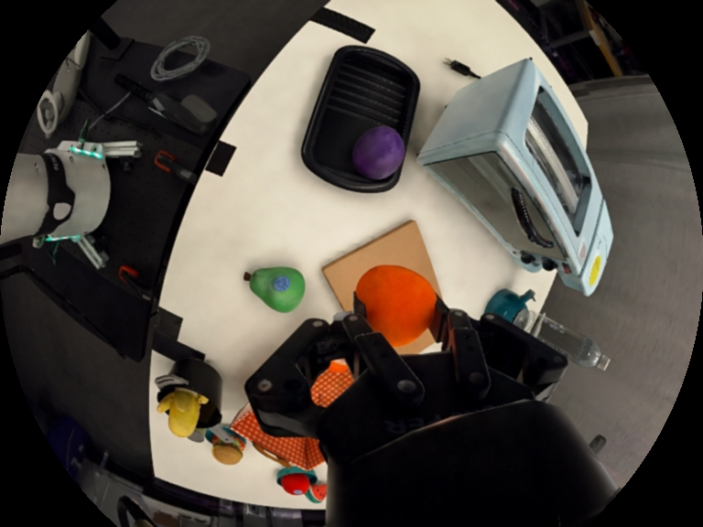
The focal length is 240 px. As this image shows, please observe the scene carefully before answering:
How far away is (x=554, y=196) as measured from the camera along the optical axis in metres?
0.23

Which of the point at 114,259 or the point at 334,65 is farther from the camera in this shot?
the point at 114,259

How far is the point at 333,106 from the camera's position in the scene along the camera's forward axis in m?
0.32

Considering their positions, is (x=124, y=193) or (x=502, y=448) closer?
(x=502, y=448)

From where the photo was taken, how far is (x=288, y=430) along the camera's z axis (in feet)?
0.25

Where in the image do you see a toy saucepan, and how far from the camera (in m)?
(201, 377), 0.311 m

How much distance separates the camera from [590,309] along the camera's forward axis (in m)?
0.66

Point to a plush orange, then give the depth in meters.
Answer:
[391,295], 0.138 meters

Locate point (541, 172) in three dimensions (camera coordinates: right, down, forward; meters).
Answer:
(0.224, -0.107, 0.211)

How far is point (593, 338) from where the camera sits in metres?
0.61

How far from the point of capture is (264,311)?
0.37 metres

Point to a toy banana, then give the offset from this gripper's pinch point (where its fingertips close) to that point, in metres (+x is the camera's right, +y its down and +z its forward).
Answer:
[187,406], offset (-0.285, 0.195, 0.098)

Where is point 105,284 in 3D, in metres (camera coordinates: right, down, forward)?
(-0.512, 0.043, 0.319)

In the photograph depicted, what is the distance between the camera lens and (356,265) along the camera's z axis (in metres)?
0.38

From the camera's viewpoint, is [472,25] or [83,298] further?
[472,25]

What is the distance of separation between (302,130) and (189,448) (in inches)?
29.67

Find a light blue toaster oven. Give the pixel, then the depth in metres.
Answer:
(459, 152), 0.254 metres

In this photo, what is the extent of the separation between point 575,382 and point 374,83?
1231 millimetres

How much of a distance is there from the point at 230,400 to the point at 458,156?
0.57 metres

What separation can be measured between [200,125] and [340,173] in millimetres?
236

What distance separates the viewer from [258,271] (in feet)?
1.08
